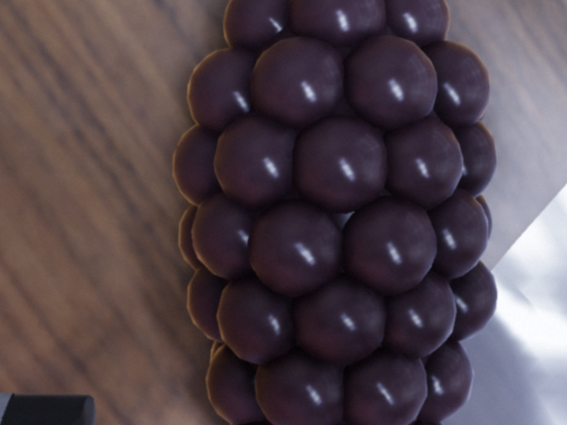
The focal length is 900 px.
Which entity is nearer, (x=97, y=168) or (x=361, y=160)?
(x=361, y=160)

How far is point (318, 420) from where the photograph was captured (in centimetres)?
15.6

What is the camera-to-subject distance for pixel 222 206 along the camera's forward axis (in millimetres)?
159

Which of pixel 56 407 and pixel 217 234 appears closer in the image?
pixel 56 407

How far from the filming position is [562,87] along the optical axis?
20.8cm

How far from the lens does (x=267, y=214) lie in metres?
0.153

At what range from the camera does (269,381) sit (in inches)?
6.19

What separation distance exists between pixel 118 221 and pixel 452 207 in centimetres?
8.8

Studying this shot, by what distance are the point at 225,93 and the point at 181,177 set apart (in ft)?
0.060

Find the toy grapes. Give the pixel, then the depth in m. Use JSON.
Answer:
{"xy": [359, 221], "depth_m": 0.151}

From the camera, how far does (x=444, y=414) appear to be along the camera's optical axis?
6.57 inches

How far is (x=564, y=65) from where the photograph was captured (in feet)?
0.680

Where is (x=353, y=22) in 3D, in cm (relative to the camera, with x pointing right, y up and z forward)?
(1.2, 3.3, 15.5)

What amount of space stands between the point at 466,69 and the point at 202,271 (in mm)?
62

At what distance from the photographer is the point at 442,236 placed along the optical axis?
157 millimetres

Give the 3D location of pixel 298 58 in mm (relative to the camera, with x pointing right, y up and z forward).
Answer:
(2, 26, 150)

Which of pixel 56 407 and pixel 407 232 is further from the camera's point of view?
pixel 407 232

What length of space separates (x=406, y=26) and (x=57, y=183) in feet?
0.310
